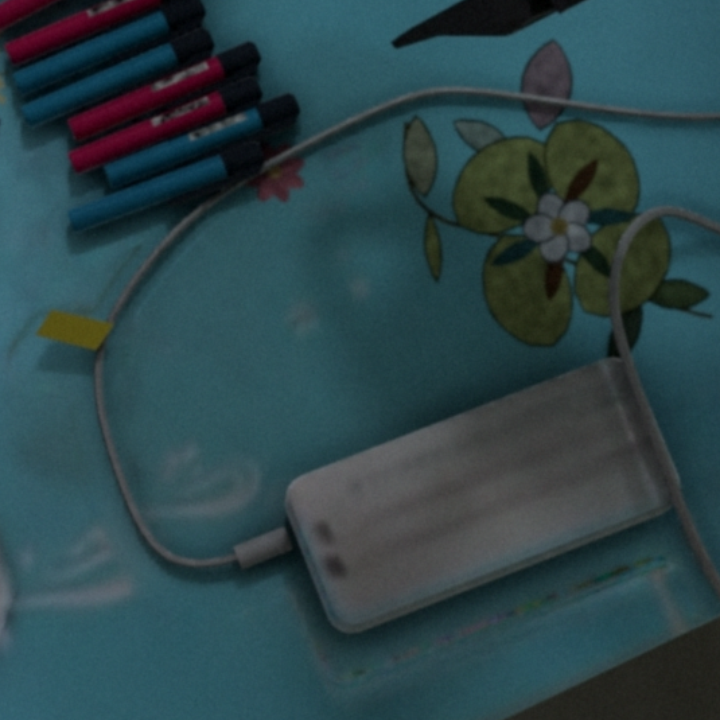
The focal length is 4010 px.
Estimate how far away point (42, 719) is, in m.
1.620
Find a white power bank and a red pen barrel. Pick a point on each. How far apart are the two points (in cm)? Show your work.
White power bank: pixel (475, 512), depth ~ 160.8 cm
Red pen barrel: pixel (156, 131), depth ~ 165.2 cm
Difference across the image ~ 20.1 cm
Depth difference = 165.2 - 160.8 = 4.4 cm
Total distance = sqrt(difference across the image**2 + depth difference**2) = sqrt(20.1**2 + 4.4**2) = 20.6 cm
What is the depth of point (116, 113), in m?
1.653
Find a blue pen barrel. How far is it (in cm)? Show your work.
Location: (132, 70)
Edges: (25, 120), (212, 40)
Span in the image = sqrt((212 - 25)**2 + (120 - 40)**2) = 203 px
Actual span ~ 8.4 cm
Depth = focal length * actual span / span in the image = 4010 * 8.4 / 203 = 165.9 cm
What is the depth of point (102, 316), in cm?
164.9
